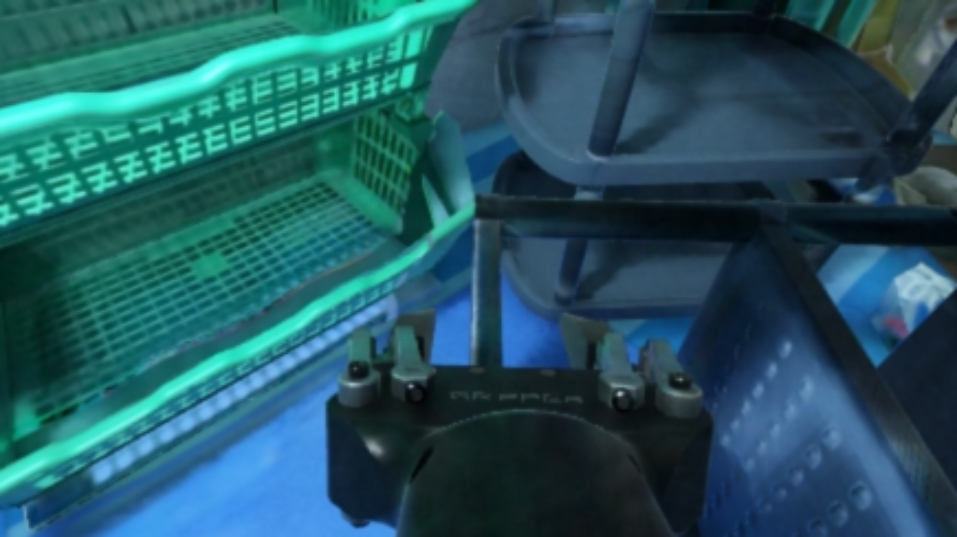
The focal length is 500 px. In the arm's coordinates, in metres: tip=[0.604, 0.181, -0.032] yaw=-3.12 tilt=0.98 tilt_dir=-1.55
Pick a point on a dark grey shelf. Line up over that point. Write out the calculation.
Dark grey shelf: pixel (729, 122)
Going straight down, the gripper lands at: (494, 351)
Offset right in the image ≈ 0.255 m
Offset up in the image ≈ 0.338 m
Image right, in the arm's axes = (cos(yaw), sin(yaw)) = (cos(-3.12), sin(-3.12)) = (-1.000, -0.022)
Image up, in the arm's axes = (-sin(yaw), cos(yaw)) = (0.022, -1.000)
Move = offset right × image right + offset up × image up = 0.255 × (-1.000, -0.022) + 0.338 × (0.022, -1.000) = (-0.248, -0.344) m
New position = tip + move = (0.604, 0.181) + (-0.248, -0.344) = (0.356, -0.163) m
Distance to move = √((-0.248)² + (-0.344)²) = 0.424 m
Lined up before the move (within 0.02 m)? 0.424 ≥ 0.02, so no
